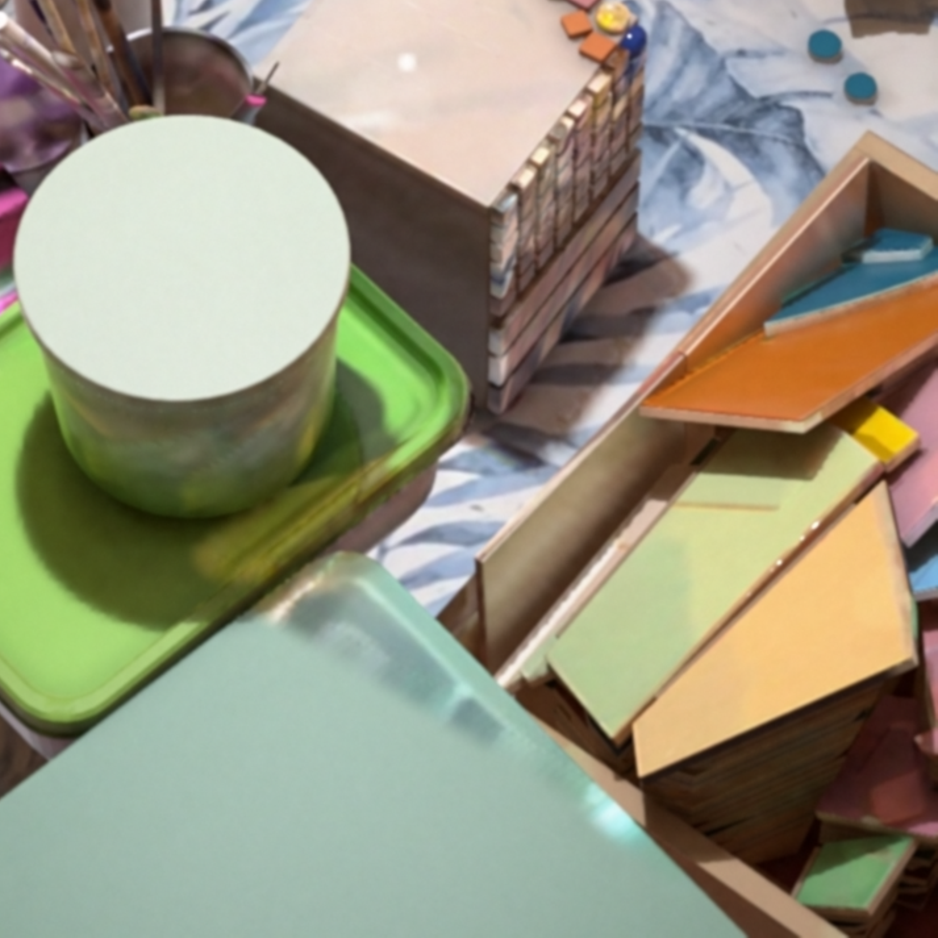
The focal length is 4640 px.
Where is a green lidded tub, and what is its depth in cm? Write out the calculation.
Pixel: (196, 357)
Edge pixels: (181, 116), (181, 516)
Span in pixels = 516 - 116 = 400 px
True span ≈ 13.5 cm
Depth = focal length * true span / span in pixels = 4640 * 13.5 / 400 = 156.6 cm
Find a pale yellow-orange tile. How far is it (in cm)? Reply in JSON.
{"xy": [801, 649], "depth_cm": 157.5}
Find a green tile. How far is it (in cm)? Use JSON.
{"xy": [845, 863], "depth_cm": 159.9}
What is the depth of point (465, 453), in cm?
178.1
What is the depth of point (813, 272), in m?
1.74
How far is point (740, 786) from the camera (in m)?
1.59
